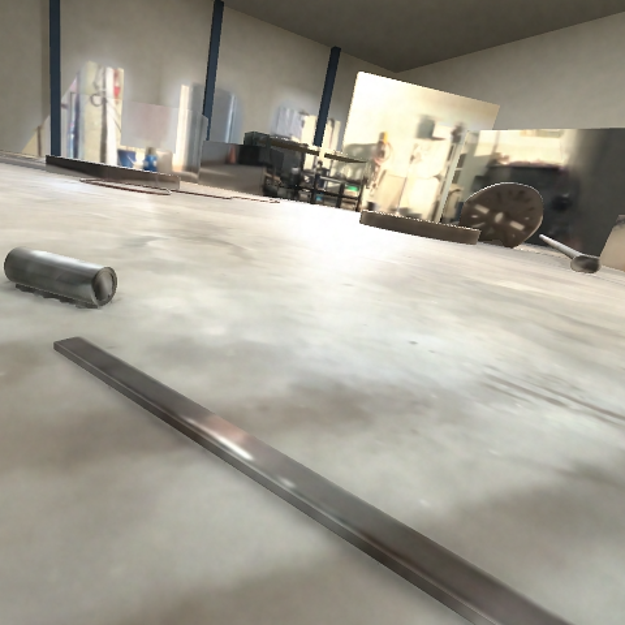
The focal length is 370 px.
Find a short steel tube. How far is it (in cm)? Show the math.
Location: (77, 285)
Opposite edges: (5, 261), (115, 289)
Apparent span = √((115 − 5)² + (289 − 261)²) = 114 px
True span ≈ 8.7 cm
Distance = focal length × true span / apparent span = 370 × 8.7 / 114 = 28.2 cm
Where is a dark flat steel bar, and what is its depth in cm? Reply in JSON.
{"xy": [330, 511], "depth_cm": 13.2}
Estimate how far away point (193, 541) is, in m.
0.12
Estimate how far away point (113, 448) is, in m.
0.15
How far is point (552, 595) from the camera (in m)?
0.12
